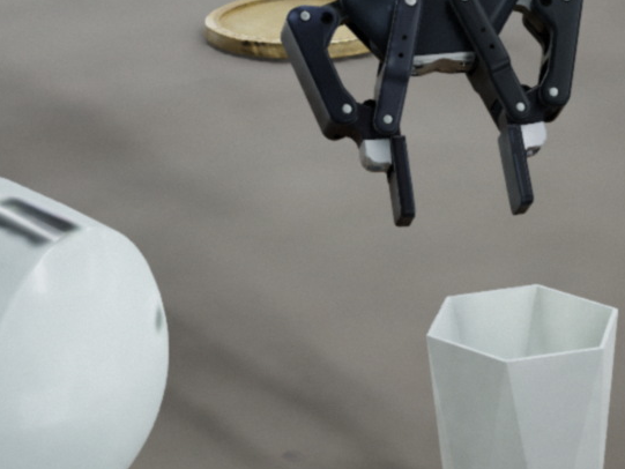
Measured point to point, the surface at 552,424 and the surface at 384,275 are 0.4 meters apart.
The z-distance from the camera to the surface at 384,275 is 1.6 meters.
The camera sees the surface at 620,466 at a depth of 1.4 meters.
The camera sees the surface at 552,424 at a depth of 1.2 meters.
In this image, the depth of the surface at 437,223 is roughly 1.7 meters.
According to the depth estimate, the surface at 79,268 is 0.9 meters from the camera.
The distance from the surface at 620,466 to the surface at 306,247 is 0.3 meters.
